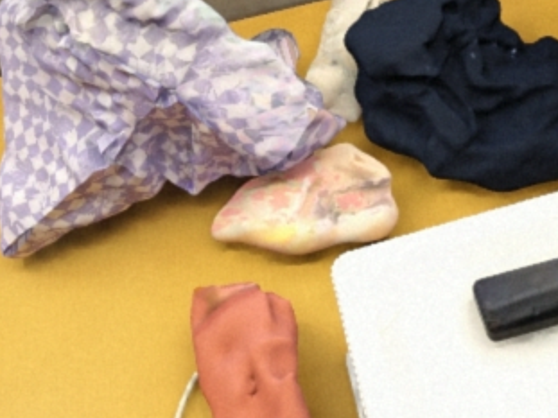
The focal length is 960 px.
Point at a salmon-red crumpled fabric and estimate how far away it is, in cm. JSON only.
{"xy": [257, 372], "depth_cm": 78.4}
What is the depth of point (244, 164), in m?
0.928
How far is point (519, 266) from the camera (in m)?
0.735
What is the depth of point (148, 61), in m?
0.824
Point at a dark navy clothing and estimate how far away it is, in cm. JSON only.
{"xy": [420, 76], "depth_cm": 92.8}
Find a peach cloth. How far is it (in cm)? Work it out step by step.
Location: (286, 207)
Endpoints: (213, 220), (391, 185)
Size in pixels = sqrt((391 - 213)^2 + (220 - 185)^2) = 181 px
Real size: about 18.0 cm
Depth = focal length * real size / size in pixels = 960 * 18.0 / 181 = 95.5 cm
